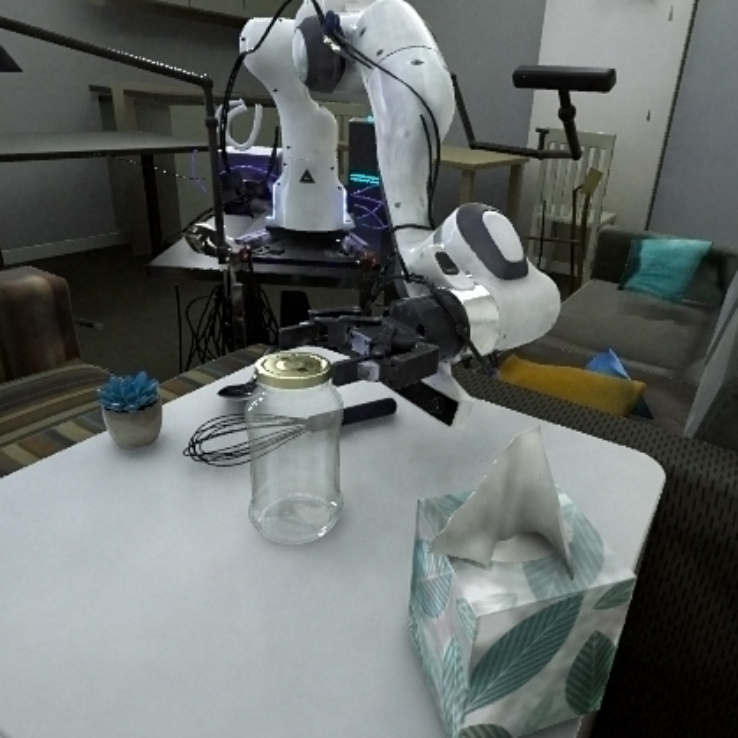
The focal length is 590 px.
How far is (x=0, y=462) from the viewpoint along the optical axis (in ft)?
2.56

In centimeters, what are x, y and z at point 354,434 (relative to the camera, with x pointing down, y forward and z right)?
(8.0, 75.7, -1.3)

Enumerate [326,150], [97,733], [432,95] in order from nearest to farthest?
[97,733] < [432,95] < [326,150]

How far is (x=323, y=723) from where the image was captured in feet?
1.39

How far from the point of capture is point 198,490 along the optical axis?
65.5 centimetres

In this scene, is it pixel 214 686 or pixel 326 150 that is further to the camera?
pixel 326 150

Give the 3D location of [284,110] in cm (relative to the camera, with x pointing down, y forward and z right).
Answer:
(-50.5, 116.9, -15.7)

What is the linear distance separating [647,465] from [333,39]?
684 millimetres

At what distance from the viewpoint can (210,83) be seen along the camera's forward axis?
3.494ft

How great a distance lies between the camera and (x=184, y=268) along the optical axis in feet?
3.78

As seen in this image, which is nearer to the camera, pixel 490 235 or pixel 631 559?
pixel 631 559

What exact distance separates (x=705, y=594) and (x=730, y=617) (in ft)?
0.15

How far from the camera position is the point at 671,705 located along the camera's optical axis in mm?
914

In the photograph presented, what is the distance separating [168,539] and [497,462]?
353 mm

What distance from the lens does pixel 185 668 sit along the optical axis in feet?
1.53

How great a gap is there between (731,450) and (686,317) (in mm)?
1156

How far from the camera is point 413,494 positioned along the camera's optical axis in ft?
2.13
